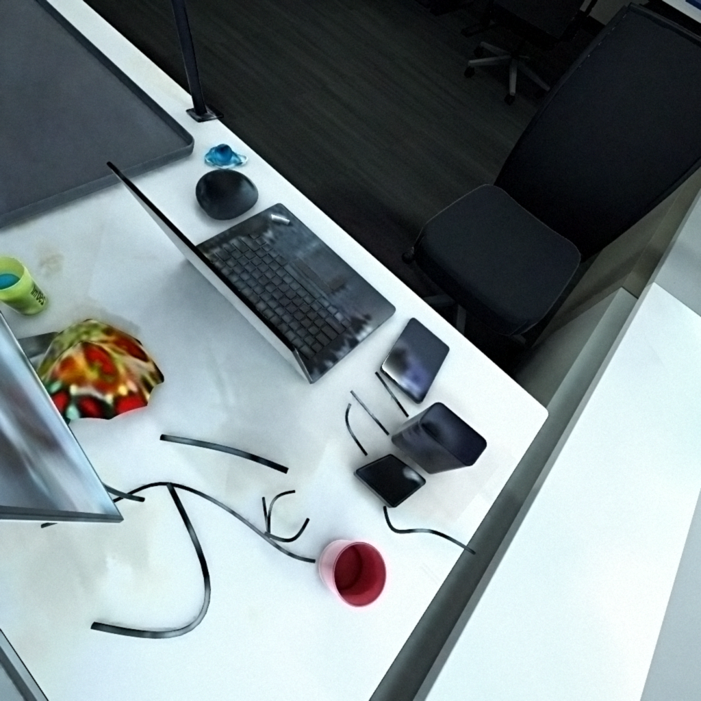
**Camera-wise, the flat black square at (x=392, y=476) or the black computer mouse at (x=235, y=187), which is closer?**
The flat black square.

**How far off is the phone at (x=422, y=348) from whoever took this picture?**
Estimated at 68.1 cm.

**Estimate depth: the dark speaker at (x=435, y=428).**
It's about 48.2 cm away.

**Let me know the depth of the grey laptop at (x=307, y=315).**
About 65.0 cm from the camera.

